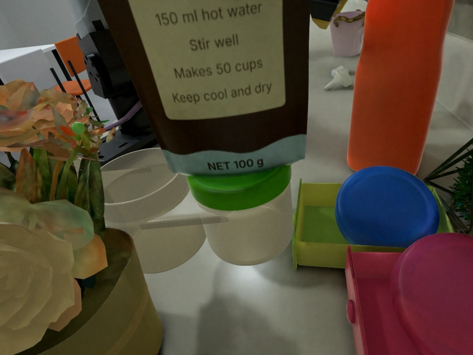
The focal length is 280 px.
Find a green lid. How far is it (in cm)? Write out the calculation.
Pixel: (228, 198)
Endpoints: (192, 195), (287, 185)
Size in pixels = sqrt((287 - 192)^2 + (195 - 185)^2) = 96 px
Actual size: about 7.2 cm
Depth = focal length * actual size / size in pixels = 280 * 7.2 / 96 = 21.0 cm
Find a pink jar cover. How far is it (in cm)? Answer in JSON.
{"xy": [436, 313], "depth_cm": 16.9}
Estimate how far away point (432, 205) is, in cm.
23.2
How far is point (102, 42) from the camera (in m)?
0.334
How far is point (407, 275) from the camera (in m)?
0.181
